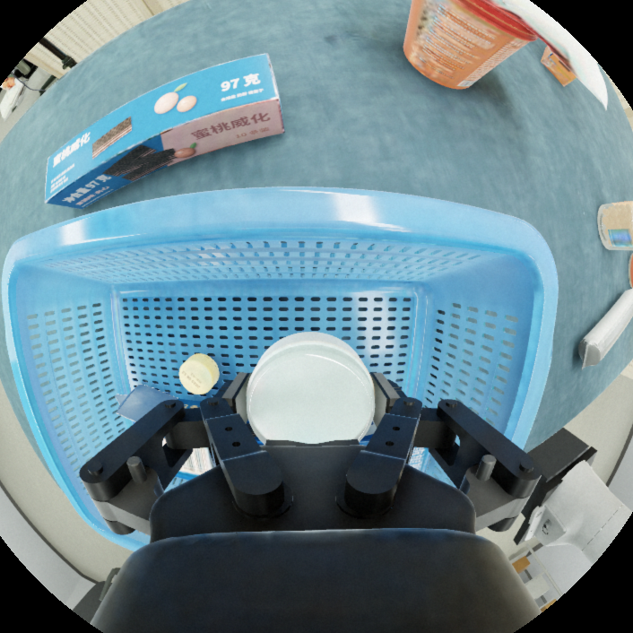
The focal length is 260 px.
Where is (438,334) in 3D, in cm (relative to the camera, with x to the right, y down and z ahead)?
(9.4, 1.4, 18.7)

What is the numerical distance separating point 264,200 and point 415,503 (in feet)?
0.340

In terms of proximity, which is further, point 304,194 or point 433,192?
point 433,192

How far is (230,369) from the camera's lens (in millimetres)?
203

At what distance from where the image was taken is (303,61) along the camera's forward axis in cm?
16.0

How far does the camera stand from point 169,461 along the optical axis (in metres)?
0.083

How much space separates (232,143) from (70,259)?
0.147m

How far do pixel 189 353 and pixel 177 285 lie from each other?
57 mm

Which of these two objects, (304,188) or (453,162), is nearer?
(304,188)

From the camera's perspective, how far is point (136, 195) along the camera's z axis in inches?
6.97

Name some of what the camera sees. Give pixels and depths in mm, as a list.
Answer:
- blue basket (491, 260): 113 mm
- wrapped biscuit pack (597, 340): 192 mm
- blue cookie box (143, 142): 123 mm
- red bucket (463, 61): 120 mm

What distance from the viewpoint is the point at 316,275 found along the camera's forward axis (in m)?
0.176

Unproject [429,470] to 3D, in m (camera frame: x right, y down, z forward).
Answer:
(0.098, 0.133, 0.187)

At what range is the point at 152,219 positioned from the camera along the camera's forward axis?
85 millimetres

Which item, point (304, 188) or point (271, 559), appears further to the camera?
point (304, 188)

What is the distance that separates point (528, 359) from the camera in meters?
0.108

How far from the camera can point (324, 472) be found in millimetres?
65

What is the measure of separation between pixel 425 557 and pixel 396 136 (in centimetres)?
24.5
